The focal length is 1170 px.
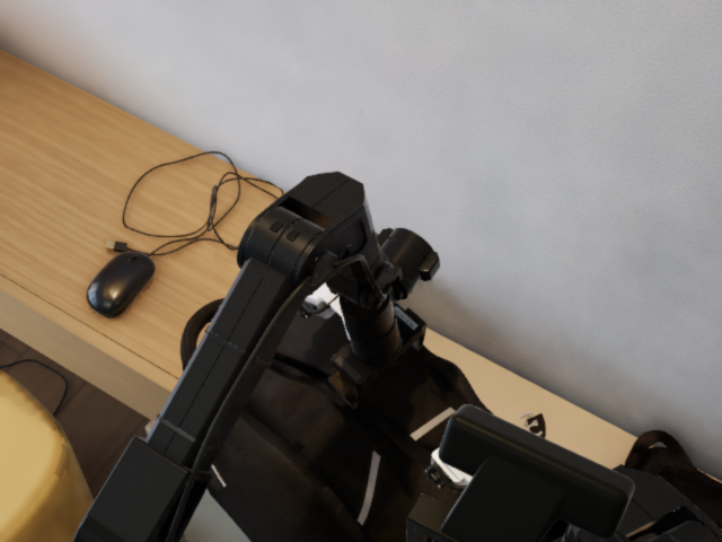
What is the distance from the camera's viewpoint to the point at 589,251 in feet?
4.71

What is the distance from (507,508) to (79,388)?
1965 mm

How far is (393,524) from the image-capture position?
1.37 metres

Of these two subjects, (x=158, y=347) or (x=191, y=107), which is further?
(x=191, y=107)

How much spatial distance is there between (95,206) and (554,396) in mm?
734

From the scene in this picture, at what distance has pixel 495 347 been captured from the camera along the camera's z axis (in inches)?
67.85

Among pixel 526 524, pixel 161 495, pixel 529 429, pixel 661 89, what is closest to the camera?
pixel 526 524

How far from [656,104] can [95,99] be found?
0.99 meters

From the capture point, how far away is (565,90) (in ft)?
4.14

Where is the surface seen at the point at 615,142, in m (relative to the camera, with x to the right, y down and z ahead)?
(0.276, -0.139, 1.274)

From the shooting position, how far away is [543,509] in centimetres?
64.9

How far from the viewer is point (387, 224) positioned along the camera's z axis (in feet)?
5.42

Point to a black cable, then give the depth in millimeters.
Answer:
(112, 245), 1682 millimeters

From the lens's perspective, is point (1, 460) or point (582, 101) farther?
point (1, 460)

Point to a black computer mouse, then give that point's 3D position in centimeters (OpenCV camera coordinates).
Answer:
[122,276], at (-33.0, 0.7, 162.4)

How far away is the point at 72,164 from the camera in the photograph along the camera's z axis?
1.79 meters

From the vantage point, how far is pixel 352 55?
4.679 feet

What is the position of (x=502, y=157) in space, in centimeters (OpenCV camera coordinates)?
(16.9, -13.5, 140.2)

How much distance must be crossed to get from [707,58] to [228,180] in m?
0.81
